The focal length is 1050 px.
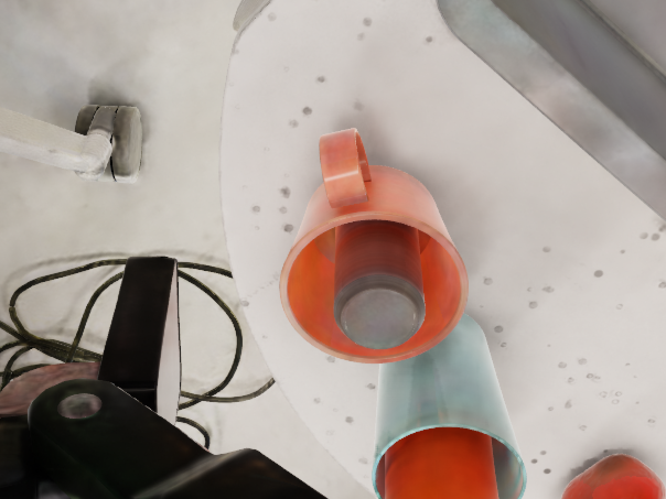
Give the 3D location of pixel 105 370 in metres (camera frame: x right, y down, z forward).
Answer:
(-0.026, 0.014, 0.122)

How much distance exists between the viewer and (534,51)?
0.323m

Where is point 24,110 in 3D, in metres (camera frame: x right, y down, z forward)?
(-0.290, -0.131, 0.967)

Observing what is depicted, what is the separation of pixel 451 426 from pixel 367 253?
5.8 centimetres

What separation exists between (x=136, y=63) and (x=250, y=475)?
88.3 centimetres

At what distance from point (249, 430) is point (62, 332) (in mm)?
240

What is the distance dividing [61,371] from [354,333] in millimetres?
195

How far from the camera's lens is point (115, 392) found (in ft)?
0.366

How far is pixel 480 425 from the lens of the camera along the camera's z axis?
32.7 cm

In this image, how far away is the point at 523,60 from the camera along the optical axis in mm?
325

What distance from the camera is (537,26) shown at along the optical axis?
0.332 meters

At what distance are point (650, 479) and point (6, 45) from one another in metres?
0.724

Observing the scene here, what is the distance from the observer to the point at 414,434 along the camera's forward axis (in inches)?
13.36

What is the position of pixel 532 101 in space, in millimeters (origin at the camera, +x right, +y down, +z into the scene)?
(63, -47, 334)

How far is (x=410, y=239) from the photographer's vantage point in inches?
13.08

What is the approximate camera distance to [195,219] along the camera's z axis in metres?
1.034

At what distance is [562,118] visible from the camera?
0.337 meters
